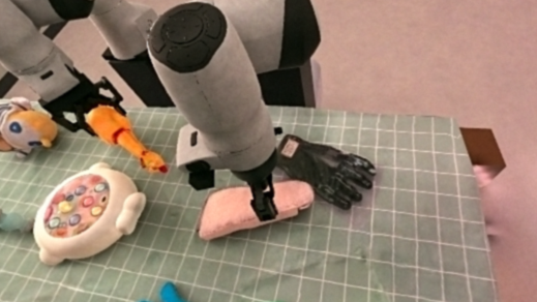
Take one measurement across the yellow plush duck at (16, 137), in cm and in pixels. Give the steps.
Real size ≈ 14.2 cm
Opposite edges: (7, 102), (21, 157)
Size in the image = √((21 − 7)² + (157 − 102)²) = 57 px
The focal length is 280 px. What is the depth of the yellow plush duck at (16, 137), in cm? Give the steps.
Depth = focal length × real size / size in the image = 280 × 14.2 / 57 = 69.8 cm
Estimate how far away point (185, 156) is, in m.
0.352
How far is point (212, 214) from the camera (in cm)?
54.9
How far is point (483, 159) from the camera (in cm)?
111.0
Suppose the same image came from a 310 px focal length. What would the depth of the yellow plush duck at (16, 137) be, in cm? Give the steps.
Depth = focal length × real size / size in the image = 310 × 14.2 / 57 = 77.2 cm
